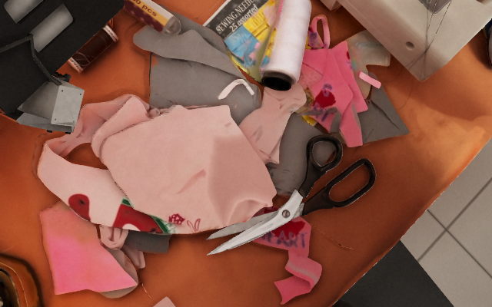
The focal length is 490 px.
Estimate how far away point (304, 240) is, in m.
0.534
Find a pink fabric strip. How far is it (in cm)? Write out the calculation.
Position in the image: (290, 240)
Opposite edges: (279, 227), (308, 292)
Apparent size = √((308 − 279)² + (292 − 227)²) = 71 px
Real size ≈ 7.7 cm
Distance = focal length × real size / apparent size = 490 × 7.7 / 71 = 53.1 cm
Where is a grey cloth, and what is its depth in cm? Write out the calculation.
Position in the image: (188, 54)
Opposite edges: (136, 32), (245, 117)
Apparent size = √((245 − 136)² + (117 − 32)²) = 138 px
Real size ≈ 15.3 cm
Distance = focal length × real size / apparent size = 490 × 15.3 / 138 = 54.3 cm
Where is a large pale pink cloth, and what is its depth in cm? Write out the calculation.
Position in the image: (156, 186)
Opposite edges: (46, 186), (268, 171)
Apparent size = √((268 − 46)² + (186 − 171)²) = 223 px
Real size ≈ 23.2 cm
Distance = focal length × real size / apparent size = 490 × 23.2 / 223 = 51.0 cm
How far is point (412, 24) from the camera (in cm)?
51.3
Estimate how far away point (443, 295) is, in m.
0.948
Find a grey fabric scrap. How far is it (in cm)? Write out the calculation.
Position in the image: (383, 115)
Opposite edges: (371, 91), (384, 138)
Apparent size = √((384 − 371)² + (138 − 91)²) = 49 px
Real size ≈ 5.8 cm
Distance = focal length × real size / apparent size = 490 × 5.8 / 49 = 58.0 cm
